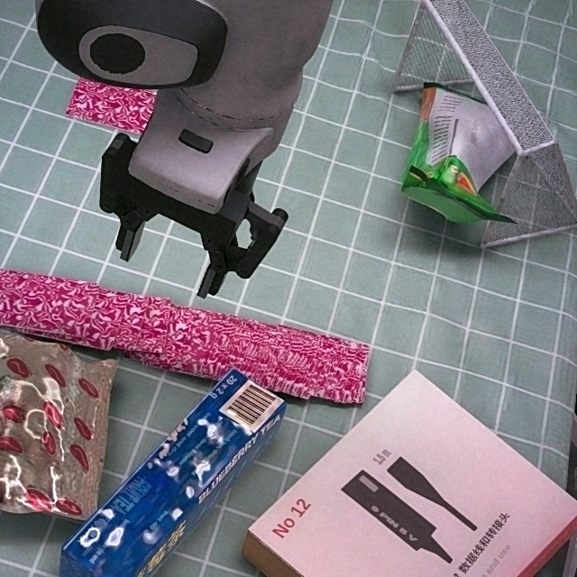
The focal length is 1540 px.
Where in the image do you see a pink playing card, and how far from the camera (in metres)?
(38, 292), 1.243 metres

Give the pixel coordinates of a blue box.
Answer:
(118, 529)

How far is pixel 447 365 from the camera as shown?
4.181 ft

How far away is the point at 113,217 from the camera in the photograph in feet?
4.304

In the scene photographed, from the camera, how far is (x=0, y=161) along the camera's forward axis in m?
1.327

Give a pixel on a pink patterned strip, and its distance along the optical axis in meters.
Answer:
(194, 348), 1.231 meters

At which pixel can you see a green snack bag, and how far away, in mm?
(443,159), 1326 mm

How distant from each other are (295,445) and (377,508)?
0.104m

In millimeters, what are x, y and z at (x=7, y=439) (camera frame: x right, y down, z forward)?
(-203, 109, 1114)

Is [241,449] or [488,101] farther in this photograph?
[488,101]

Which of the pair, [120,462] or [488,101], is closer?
[120,462]

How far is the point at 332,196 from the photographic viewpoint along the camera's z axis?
1.374 metres

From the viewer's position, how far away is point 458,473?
45.59 inches

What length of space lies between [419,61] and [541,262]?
9.08 inches

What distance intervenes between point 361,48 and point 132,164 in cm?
57.7

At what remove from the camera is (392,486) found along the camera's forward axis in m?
1.141

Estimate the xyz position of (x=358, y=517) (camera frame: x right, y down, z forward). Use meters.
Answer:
(0.051, 0.167, 1.121)

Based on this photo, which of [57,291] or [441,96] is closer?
[57,291]

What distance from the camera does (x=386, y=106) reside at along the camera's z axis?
1455 mm

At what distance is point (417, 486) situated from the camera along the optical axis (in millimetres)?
1144

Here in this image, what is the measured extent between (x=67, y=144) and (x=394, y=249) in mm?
302
